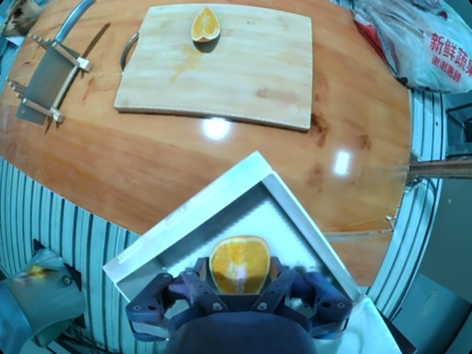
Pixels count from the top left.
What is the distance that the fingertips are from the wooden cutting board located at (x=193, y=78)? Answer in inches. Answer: 10.8 in
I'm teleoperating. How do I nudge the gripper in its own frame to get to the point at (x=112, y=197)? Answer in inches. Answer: 8.7 in left, 2.2 in up and 4.3 in forward
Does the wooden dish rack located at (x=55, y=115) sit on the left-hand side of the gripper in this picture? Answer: yes
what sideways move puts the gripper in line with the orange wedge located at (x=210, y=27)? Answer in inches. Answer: 1.7 in left
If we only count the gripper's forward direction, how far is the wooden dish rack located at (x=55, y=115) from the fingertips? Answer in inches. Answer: 3.5 in
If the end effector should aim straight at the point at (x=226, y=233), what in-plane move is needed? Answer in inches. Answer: 0.5 in left and 1.2 in up
